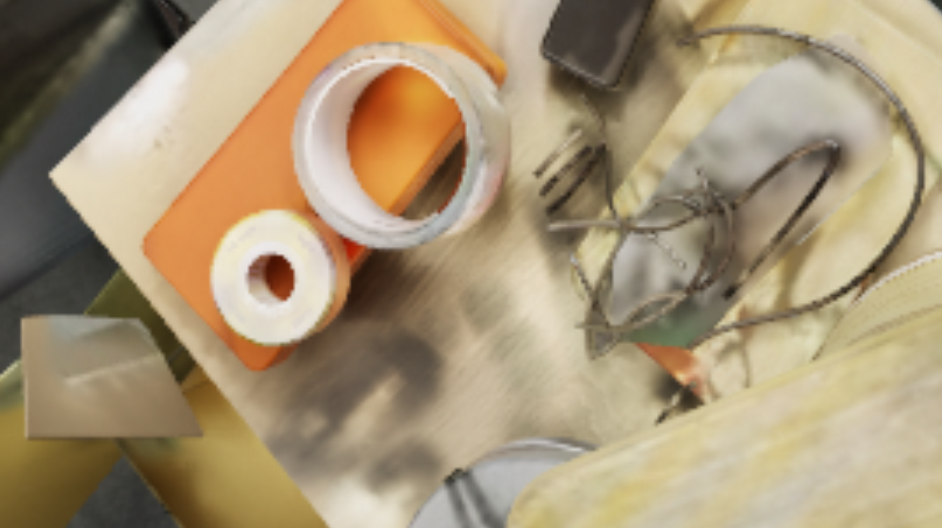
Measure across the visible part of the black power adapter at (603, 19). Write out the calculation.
Physical size ≈ 4.5 cm
Opposite edges: (560, 1), (647, 38)
Size in pixels = √((647 - 560)² + (38 - 1)²) = 95 px
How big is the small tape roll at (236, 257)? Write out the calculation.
Physical size ≈ 6.9 cm
Opposite edges: (210, 277), (349, 277)
Size in pixels = 349 - 210 = 139 px
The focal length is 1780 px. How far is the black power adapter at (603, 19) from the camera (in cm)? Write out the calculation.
Depth = focal length · physical size / size in pixels = 1780 · 4.5 / 95 = 84.3 cm
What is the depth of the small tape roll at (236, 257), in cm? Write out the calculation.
Depth = focal length · physical size / size in pixels = 1780 · 6.9 / 139 = 88.4 cm
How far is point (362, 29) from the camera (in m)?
0.87
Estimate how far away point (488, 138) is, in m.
0.81
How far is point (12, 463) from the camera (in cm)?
160.0
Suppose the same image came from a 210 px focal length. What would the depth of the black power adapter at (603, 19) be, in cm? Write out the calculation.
Depth = focal length · physical size / size in pixels = 210 · 4.5 / 95 = 9.9 cm
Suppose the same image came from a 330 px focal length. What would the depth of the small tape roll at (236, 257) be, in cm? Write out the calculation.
Depth = focal length · physical size / size in pixels = 330 · 6.9 / 139 = 16.4 cm
